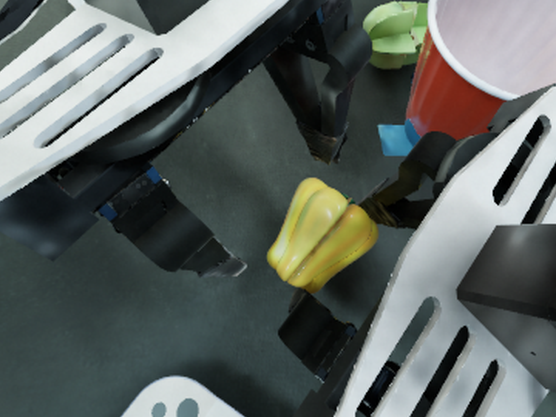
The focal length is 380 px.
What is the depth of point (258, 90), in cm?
30.9
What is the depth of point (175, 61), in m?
0.095
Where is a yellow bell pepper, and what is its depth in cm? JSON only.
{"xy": [297, 243], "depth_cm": 20.4}
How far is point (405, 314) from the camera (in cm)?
10.5
